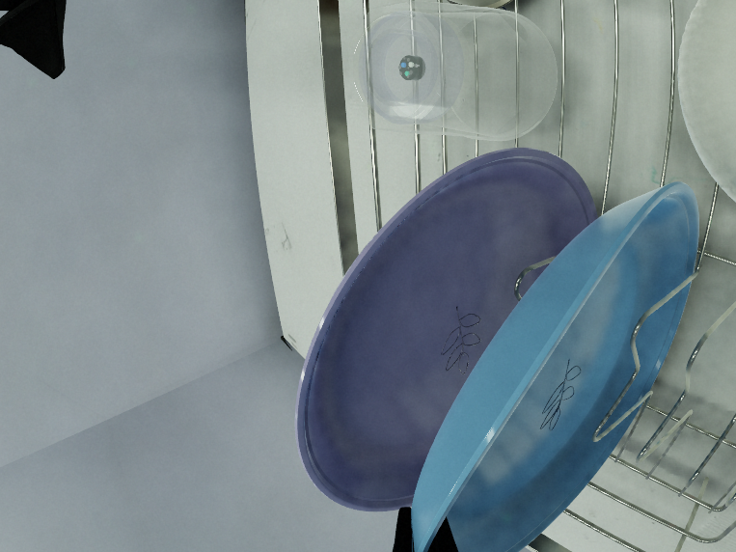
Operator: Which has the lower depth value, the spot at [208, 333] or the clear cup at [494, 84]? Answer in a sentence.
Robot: Between the spot at [208, 333] and the clear cup at [494, 84], the one that comes first in depth is the clear cup at [494, 84].
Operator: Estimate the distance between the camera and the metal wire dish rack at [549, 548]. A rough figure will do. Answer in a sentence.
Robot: Looking through the camera, the metal wire dish rack at [549, 548] is about 18 cm away.
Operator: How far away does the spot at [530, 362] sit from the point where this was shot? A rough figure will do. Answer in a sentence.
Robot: Relative to the camera, the spot at [530, 362] sits at a depth of 7 cm.
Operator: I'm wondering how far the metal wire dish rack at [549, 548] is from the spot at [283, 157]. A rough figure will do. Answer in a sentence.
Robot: A straight line from the spot at [283, 157] to the metal wire dish rack at [549, 548] would be 52 cm long.
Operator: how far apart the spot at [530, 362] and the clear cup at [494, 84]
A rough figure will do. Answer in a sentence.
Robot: Between the spot at [530, 362] and the clear cup at [494, 84], the distance is 13 cm.
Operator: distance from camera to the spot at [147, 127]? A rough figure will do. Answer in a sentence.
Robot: The spot at [147, 127] has a depth from the camera of 49 cm.
